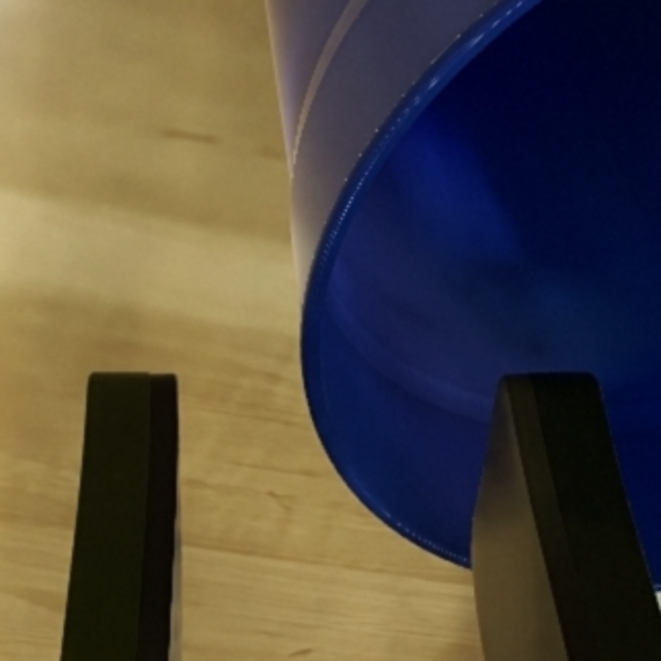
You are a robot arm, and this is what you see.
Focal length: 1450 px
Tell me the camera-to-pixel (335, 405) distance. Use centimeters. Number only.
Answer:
14.0
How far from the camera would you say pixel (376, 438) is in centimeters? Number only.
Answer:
15.0
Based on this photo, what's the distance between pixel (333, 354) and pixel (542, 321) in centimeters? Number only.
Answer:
4.5
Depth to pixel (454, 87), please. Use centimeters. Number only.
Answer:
21.5
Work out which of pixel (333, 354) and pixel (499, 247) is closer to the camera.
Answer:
pixel (333, 354)
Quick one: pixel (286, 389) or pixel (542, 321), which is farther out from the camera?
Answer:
pixel (286, 389)
